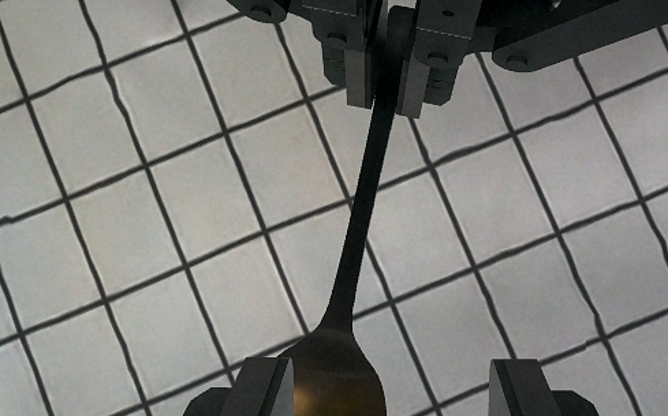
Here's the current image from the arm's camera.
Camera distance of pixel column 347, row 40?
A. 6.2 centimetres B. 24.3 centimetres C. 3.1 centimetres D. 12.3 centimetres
B
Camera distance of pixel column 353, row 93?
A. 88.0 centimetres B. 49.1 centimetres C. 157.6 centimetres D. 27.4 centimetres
D
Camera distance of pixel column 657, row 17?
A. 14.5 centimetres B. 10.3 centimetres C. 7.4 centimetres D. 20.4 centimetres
D
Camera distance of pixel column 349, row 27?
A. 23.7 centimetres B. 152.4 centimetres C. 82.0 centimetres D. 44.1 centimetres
A
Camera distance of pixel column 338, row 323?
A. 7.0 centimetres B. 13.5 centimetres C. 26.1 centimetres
C
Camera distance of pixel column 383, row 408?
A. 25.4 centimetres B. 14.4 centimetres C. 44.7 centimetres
A
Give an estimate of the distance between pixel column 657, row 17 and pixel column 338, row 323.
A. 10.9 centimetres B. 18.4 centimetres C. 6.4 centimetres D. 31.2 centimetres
A
